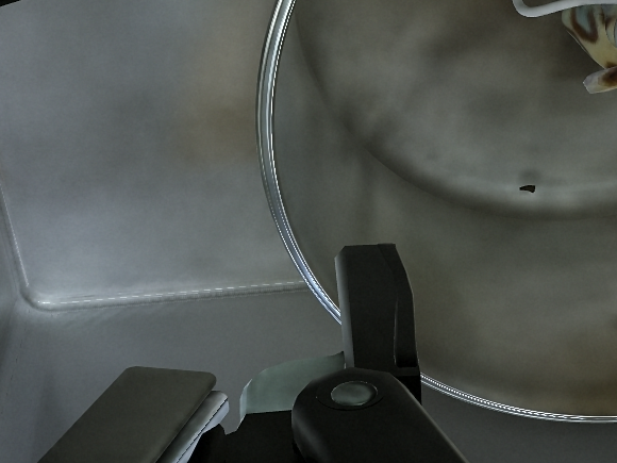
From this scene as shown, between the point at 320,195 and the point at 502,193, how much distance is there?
0.060 meters

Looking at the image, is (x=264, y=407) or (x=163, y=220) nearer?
(x=264, y=407)

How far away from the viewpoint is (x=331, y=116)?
0.256 meters

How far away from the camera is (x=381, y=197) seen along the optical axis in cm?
25.7

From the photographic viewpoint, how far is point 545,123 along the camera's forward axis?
10.63 inches

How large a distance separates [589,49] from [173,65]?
0.268 feet

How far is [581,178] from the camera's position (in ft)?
0.909

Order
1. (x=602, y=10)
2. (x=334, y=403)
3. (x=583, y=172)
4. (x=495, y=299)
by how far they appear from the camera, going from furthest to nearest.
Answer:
(x=583, y=172) → (x=495, y=299) → (x=602, y=10) → (x=334, y=403)

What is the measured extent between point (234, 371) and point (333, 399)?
153 mm

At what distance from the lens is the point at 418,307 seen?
0.240 metres

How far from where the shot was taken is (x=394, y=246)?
16.4 centimetres

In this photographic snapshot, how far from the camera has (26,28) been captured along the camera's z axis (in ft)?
0.831

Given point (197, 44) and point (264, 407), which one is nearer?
point (264, 407)

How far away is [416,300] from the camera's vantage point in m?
0.241

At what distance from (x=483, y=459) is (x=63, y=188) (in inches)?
4.08

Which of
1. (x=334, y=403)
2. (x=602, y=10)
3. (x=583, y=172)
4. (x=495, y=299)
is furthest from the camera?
(x=583, y=172)

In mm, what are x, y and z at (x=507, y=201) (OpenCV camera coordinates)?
(43, -6, 276)

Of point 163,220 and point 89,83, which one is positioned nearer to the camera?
point 89,83

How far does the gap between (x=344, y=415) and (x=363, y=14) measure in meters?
0.144

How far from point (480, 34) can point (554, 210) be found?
44 millimetres

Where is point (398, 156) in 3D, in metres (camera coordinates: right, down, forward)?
(0.019, -0.015, 0.268)

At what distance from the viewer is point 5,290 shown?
0.920 feet

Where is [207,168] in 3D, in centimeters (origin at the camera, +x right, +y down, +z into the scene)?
(-2.1, -1.3, 27.4)
